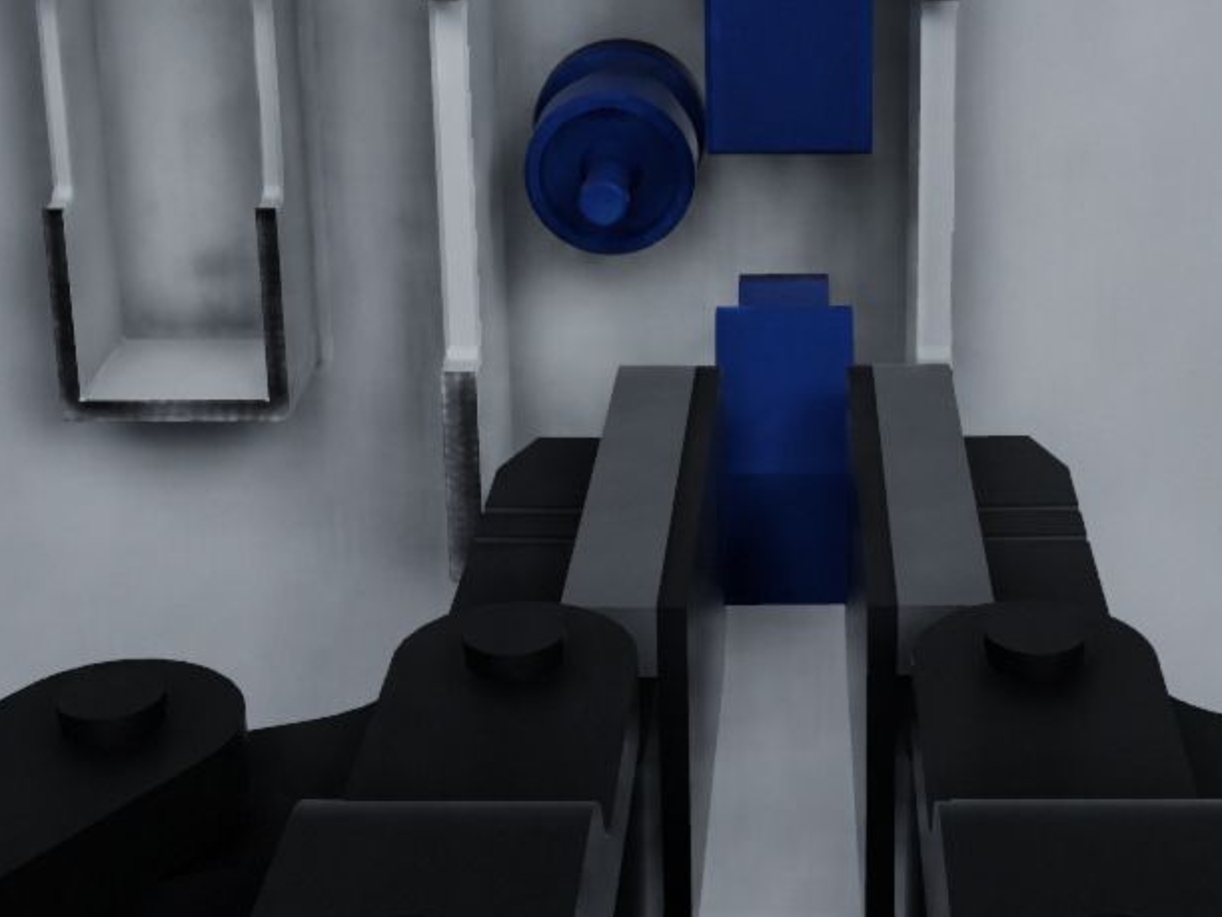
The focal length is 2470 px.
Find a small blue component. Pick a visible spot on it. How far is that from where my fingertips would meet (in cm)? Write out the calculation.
Where the fingertips would meet: at (783, 545), depth ≈ 15.9 cm
Small blue component: at (611, 190), depth ≈ 18.4 cm
Ahead = object depth − fingertip depth = 18.4 − 15.9 = 2.5 cm
Right of the fingertips ≈ -1.3 cm
Down from the fingertips ≈ -2.3 cm
Distance = √(ahead² + right² + down²) = √(2.5² + (-1.3)² + (-2.3)²) = 3.6 cm
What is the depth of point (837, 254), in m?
0.209
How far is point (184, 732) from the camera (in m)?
0.114
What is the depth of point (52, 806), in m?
0.108
